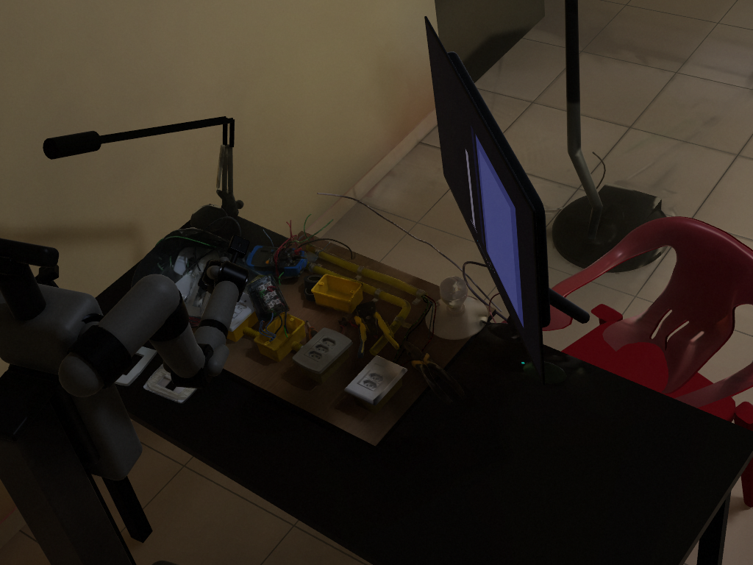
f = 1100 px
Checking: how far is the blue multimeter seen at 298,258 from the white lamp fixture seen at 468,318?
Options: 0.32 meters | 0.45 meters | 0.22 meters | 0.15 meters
0.45 meters
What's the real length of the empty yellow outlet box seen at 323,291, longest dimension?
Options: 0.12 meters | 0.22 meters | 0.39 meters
0.12 meters
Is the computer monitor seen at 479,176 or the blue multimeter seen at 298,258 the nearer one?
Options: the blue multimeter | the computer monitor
the computer monitor
